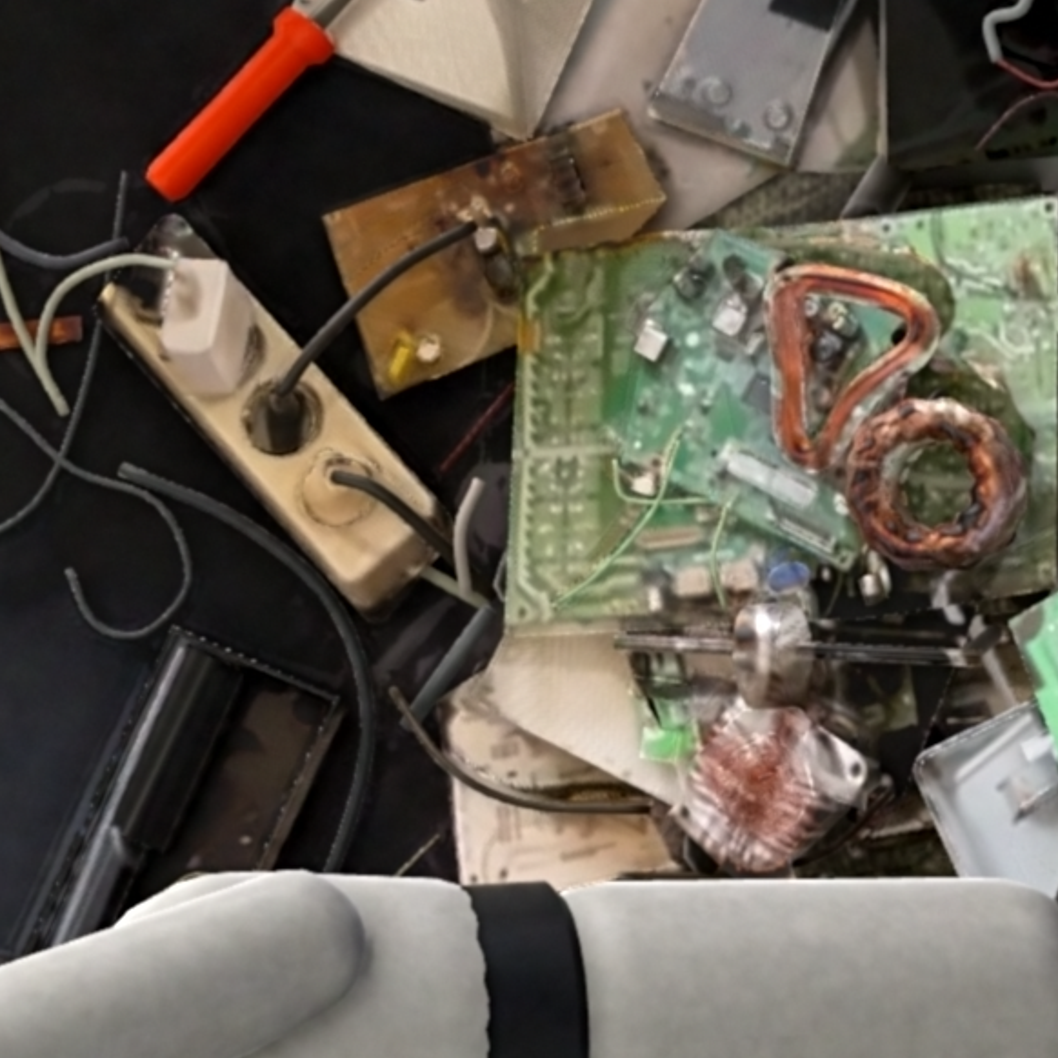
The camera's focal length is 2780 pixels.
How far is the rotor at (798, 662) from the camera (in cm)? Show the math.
Actual span ≈ 4.5 cm
Endpoints: (793, 601), (802, 705)
Span in the image = √((802 − 793)² + (705 − 601)²) = 104 px
Distance = focal length × actual span ÷ span in the image = 2780 × 4.5 ÷ 104 = 120.3 cm
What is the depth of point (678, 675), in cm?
129.9
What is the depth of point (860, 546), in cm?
125.3
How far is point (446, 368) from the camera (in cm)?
141.7
